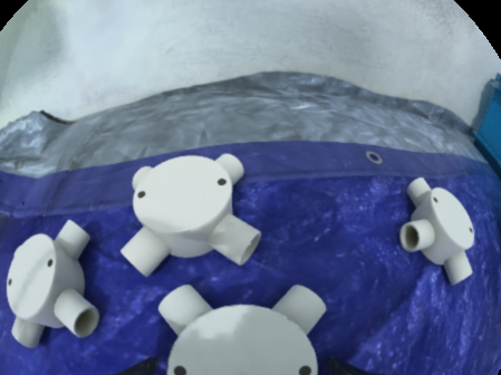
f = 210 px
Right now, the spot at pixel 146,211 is 10.1 cm from the gripper tips.
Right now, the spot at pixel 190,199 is 9.6 cm from the gripper tips.
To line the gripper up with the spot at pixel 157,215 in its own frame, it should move 5.0 cm to the left and 7.7 cm up.
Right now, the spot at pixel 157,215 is 9.3 cm from the gripper tips.
